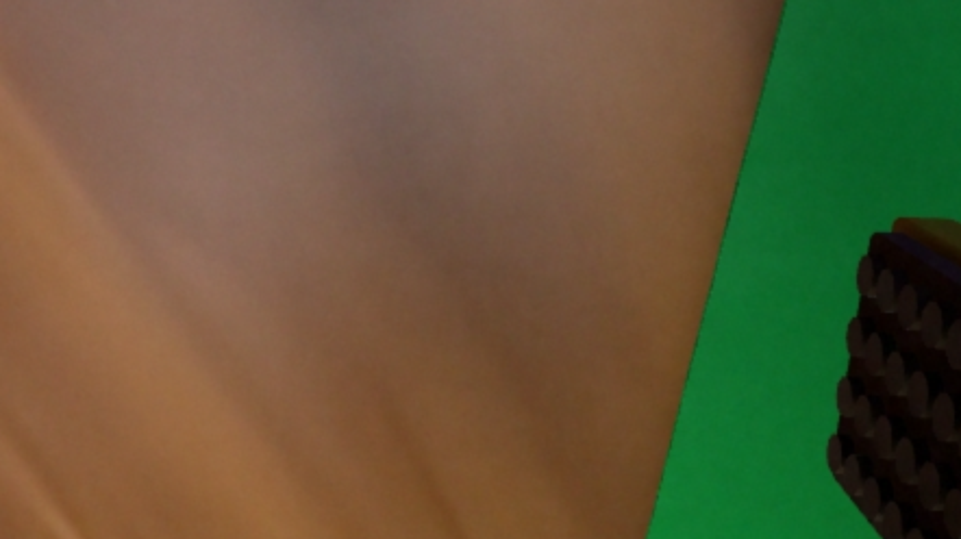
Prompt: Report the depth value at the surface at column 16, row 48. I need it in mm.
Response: 178

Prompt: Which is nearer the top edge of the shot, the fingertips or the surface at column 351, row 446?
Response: the fingertips

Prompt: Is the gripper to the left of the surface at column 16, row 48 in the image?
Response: no

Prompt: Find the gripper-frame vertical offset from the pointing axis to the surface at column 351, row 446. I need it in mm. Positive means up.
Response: -63

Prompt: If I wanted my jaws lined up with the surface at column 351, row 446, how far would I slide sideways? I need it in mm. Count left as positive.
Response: 10

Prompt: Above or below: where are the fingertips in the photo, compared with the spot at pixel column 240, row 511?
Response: above

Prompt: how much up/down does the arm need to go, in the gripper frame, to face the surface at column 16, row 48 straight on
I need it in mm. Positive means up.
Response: 14

